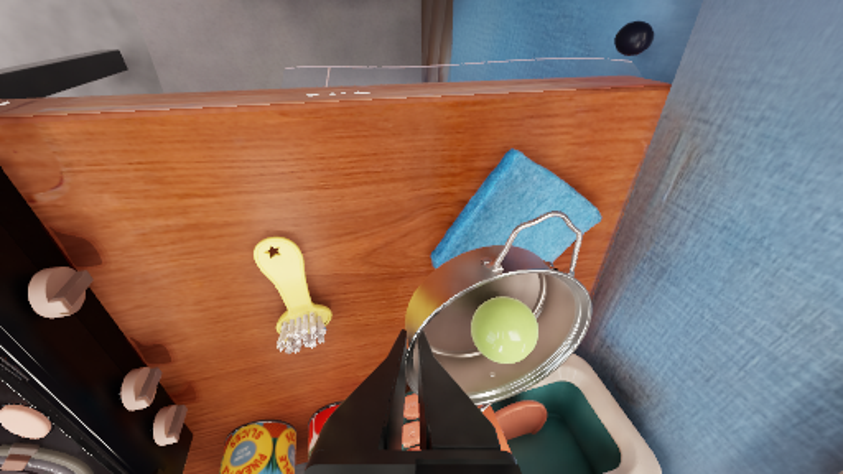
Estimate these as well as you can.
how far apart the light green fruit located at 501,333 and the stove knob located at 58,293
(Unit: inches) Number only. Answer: 9.0
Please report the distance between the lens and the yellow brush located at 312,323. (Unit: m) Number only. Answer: 0.245
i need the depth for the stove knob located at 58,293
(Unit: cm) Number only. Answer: 17.5
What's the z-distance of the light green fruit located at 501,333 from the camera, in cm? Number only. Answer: 16.2
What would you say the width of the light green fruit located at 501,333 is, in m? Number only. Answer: 0.032
